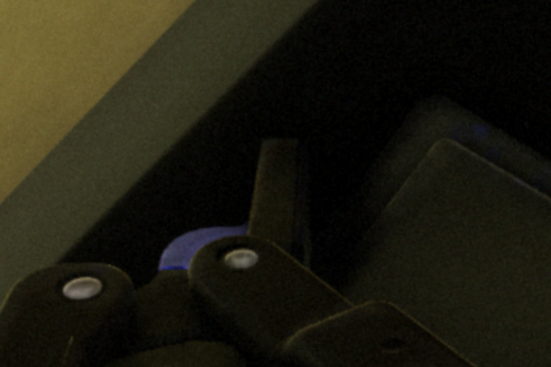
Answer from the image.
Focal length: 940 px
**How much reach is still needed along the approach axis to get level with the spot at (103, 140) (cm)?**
3.5 centimetres forward.

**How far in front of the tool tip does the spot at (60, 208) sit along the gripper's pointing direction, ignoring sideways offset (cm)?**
1.9 centimetres.

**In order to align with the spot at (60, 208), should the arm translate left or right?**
From what I can see, left.

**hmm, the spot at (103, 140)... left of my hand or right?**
Left, that's it.

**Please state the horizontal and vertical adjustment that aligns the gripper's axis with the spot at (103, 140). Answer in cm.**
Move the gripper 8.5 centimetres left and 1.0 centimetres down.

